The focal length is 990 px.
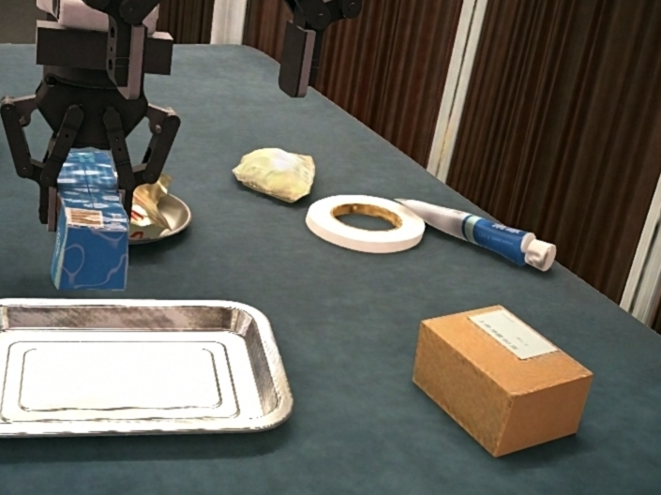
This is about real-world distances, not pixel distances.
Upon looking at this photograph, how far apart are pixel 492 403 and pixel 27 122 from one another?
0.408 m

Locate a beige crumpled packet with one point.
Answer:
(292, 180)

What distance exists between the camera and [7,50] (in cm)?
149.8

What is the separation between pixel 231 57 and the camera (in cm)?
162.4

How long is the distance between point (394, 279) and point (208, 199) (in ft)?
0.807

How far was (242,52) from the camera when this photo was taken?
5.442 ft

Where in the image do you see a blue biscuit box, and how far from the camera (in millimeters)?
(88, 226), 698 millimeters

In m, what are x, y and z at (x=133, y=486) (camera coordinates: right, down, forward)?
(-0.132, 0.160, 0.662)

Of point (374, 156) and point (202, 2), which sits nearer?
point (374, 156)

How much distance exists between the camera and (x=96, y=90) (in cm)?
74.6

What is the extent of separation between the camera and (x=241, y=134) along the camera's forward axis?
1.302 m

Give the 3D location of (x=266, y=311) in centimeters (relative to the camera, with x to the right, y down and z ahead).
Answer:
(-5.8, 5.8, 89.4)

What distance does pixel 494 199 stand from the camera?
1.292 metres

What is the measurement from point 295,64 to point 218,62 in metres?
1.093

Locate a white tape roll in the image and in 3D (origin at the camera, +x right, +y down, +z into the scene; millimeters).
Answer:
(363, 241), at (34, -6, 1026)

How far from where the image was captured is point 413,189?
1.207 metres

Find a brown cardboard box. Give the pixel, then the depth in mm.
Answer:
[501, 406], 729 mm

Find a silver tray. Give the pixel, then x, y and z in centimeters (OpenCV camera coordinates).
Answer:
[103,353], at (-18.2, 8.5, 79.2)

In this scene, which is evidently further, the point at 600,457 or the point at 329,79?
the point at 329,79

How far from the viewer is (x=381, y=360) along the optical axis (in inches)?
33.27

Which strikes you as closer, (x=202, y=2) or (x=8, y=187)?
(x=8, y=187)

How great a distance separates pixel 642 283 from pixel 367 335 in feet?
1.186
